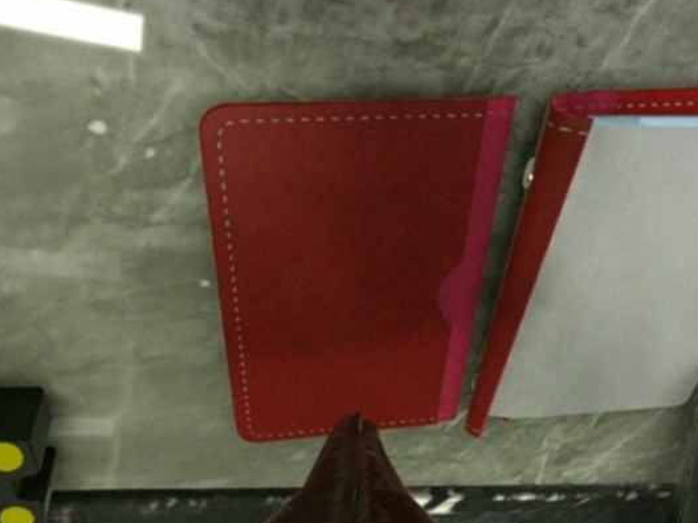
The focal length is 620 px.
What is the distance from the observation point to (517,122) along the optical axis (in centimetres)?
14.6

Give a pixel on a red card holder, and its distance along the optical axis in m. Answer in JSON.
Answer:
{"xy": [319, 221], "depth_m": 0.146}

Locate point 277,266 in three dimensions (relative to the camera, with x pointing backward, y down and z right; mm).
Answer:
(-151, 1, -17)

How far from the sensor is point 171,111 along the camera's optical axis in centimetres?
12.9

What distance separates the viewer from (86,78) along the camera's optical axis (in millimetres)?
123

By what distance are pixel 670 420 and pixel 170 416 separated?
0.590 feet

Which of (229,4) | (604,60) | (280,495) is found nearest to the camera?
(229,4)

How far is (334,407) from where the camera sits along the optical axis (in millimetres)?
182

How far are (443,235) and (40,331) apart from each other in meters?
0.102

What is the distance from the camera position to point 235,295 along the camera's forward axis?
15.4cm

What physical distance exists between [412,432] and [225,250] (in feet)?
0.311

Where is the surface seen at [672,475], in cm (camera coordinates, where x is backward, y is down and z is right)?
(-25.0, 8.9, 13.4)

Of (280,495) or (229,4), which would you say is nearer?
(229,4)

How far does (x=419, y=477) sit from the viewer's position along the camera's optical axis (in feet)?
0.709

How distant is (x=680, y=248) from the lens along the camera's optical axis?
6.41 inches

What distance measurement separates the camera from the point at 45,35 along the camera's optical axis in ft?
0.385

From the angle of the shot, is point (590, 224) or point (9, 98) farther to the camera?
point (590, 224)
